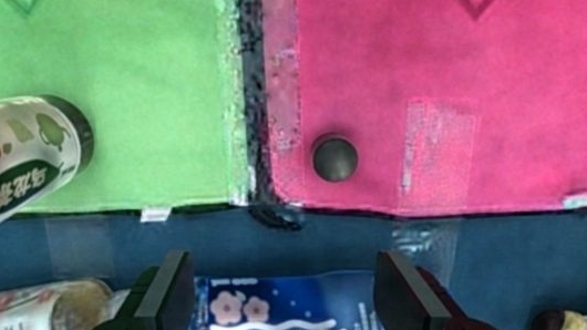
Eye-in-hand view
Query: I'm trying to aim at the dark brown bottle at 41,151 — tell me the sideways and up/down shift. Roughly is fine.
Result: 0.13 metres to the left / 0.02 metres up
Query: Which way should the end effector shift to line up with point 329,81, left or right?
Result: right
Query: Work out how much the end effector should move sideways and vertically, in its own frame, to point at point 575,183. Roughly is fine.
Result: 0.23 metres to the right / 0.02 metres down
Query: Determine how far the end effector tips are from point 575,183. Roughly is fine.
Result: 0.29 metres
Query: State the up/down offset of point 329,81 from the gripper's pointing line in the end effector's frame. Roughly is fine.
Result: 0.06 metres up
